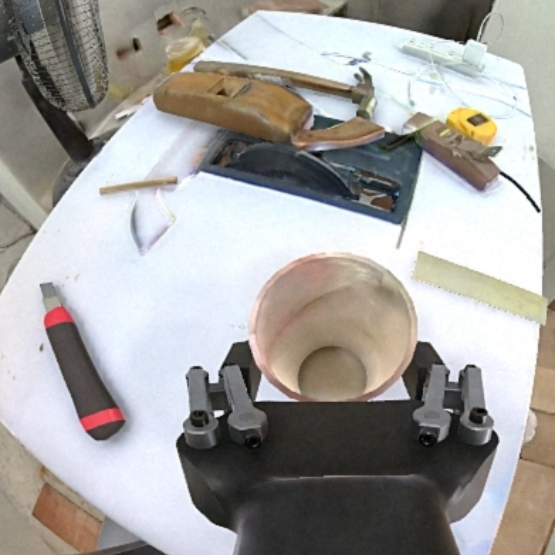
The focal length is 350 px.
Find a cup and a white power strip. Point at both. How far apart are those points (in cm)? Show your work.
Cup: at (300, 318), depth ≈ 21.0 cm
White power strip: at (454, 64), depth ≈ 49.4 cm
Gap in the image plane ≈ 45.5 cm
Depth gap = 49.4 − 21.0 = 28.4 cm
Distance = √(gap in the image plane² + depth gap²) = √(45.5² + 28.4²) = 53.6 cm
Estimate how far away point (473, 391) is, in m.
0.101
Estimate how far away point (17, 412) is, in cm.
24.9
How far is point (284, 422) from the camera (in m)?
0.097
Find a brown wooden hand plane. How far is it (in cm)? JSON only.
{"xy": [210, 101], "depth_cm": 38.3}
